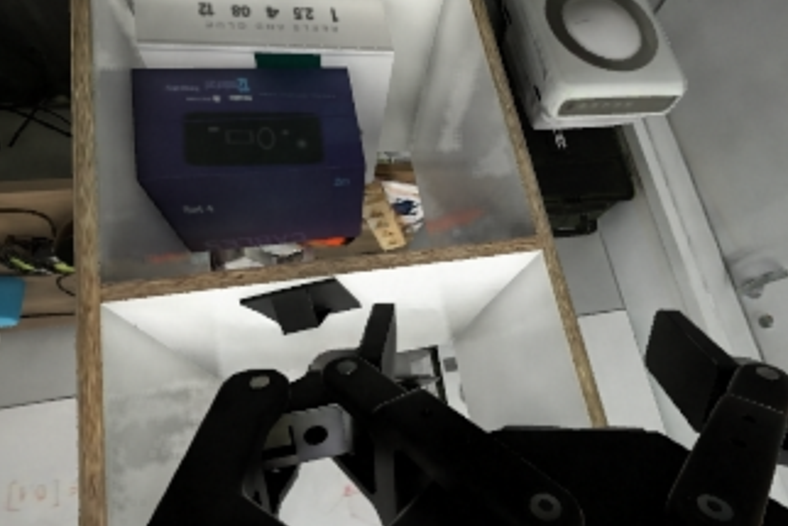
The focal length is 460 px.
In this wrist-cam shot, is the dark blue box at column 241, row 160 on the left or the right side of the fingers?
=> Left
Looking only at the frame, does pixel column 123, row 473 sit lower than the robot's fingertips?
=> Yes
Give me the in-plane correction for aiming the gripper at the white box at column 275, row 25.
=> 170 millimetres to the left, then 123 millimetres up
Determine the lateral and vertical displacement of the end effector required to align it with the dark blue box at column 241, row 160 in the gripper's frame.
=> 192 millimetres to the left, then 21 millimetres up
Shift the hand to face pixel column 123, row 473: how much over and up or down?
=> 210 millimetres to the left, then 125 millimetres down
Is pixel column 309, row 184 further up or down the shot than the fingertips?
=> Up
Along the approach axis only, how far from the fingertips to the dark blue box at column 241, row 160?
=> 252 millimetres
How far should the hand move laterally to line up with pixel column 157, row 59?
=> 260 millimetres to the left
